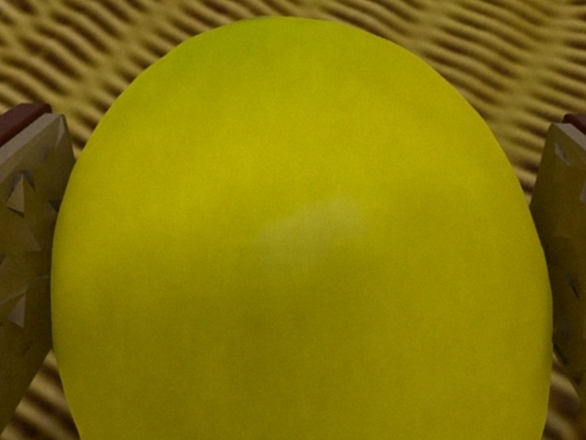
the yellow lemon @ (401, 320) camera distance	4.4 cm
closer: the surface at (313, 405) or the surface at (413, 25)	the surface at (313, 405)
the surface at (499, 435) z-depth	5.0 cm
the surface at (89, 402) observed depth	5.2 cm
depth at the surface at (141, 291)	4.6 cm
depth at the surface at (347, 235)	4.3 cm
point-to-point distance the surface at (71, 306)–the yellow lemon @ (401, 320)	3.0 cm
